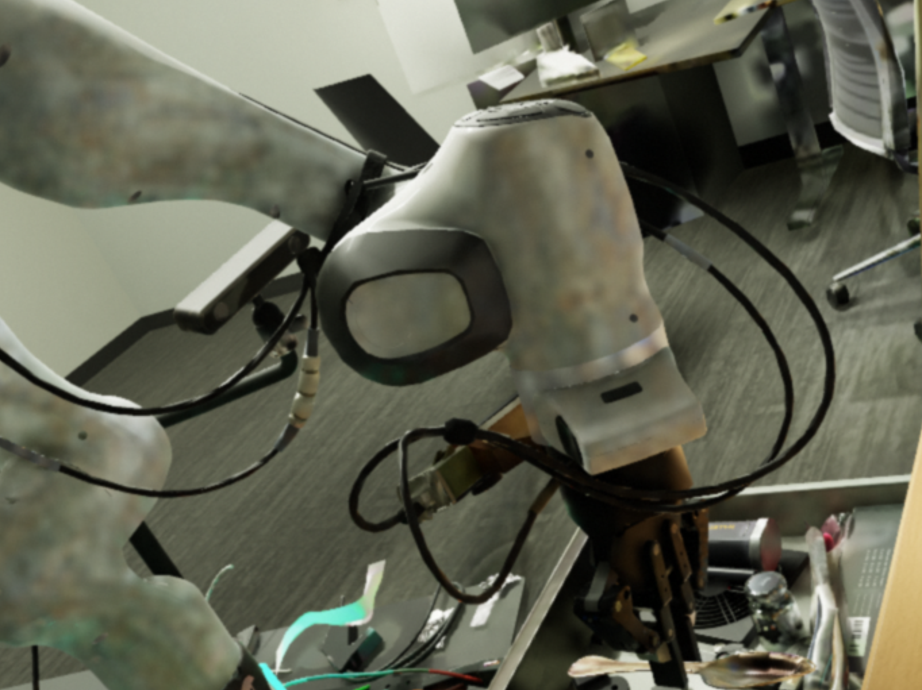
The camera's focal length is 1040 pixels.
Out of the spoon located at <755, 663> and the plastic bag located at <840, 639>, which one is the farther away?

plastic bag

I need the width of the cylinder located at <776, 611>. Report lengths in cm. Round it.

4

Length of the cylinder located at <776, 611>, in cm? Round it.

7

